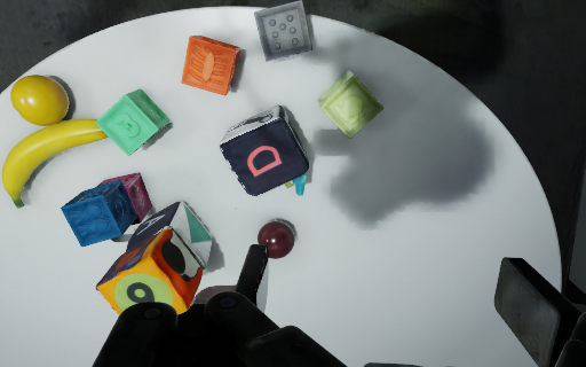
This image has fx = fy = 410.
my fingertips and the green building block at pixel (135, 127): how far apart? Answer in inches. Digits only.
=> 16.1
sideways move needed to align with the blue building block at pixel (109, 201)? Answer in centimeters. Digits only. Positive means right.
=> -25.9
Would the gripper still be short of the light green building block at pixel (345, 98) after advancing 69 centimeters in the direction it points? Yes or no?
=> No.
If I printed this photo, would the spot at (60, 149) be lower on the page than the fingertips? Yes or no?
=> No.
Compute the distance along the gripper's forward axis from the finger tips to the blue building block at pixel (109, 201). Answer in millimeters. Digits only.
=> 295
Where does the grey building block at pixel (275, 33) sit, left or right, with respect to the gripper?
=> left
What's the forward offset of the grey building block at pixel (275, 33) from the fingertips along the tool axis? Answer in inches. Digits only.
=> 13.1
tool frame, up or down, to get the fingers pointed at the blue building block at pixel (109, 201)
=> down
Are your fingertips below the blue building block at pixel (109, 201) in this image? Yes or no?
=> Yes.
